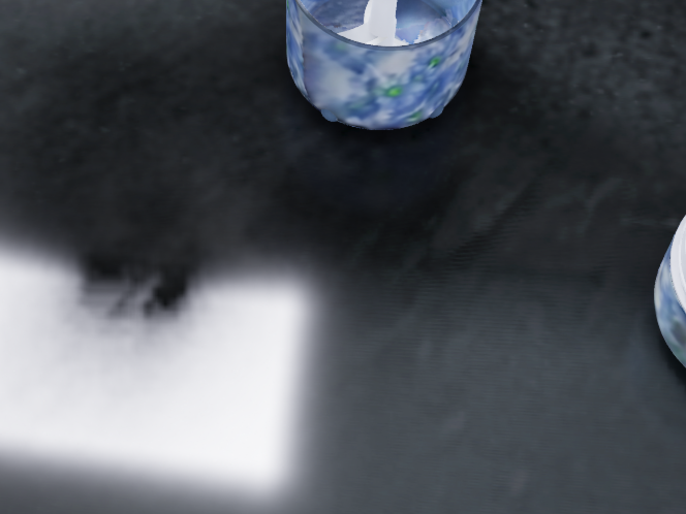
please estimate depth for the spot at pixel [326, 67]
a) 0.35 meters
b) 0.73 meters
b) 0.73 meters
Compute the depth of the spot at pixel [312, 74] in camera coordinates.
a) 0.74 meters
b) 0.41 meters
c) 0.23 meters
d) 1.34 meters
a) 0.74 meters
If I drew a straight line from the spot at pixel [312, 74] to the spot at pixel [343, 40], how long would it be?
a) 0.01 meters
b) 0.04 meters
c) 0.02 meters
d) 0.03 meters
b) 0.04 meters
